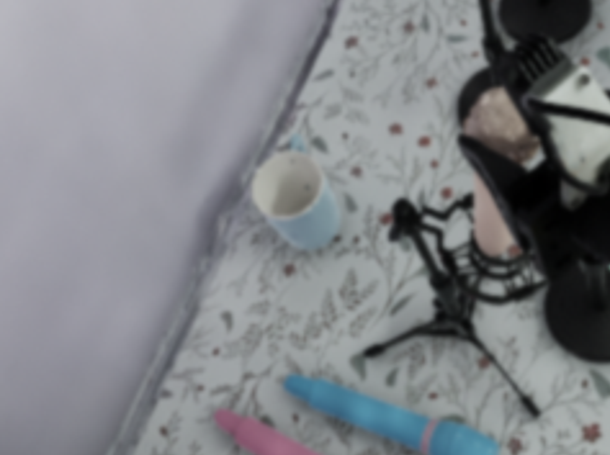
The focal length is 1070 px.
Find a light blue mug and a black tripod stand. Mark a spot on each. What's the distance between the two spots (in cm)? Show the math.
Light blue mug: at (299, 183), depth ≈ 124.0 cm
Black tripod stand: at (443, 284), depth ≈ 100.4 cm
Offset across the image ≈ 15.4 cm
Depth offset = 124.0 - 100.4 = 23.6 cm
Total distance = √(offset across the image² + depth offset²) = √(15.4² + 23.6²) = 28.2 cm
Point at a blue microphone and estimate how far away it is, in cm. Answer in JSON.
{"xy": [423, 435], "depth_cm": 106.3}
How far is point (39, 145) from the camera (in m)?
0.98
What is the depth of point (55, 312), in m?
1.06
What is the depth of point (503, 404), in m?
1.09
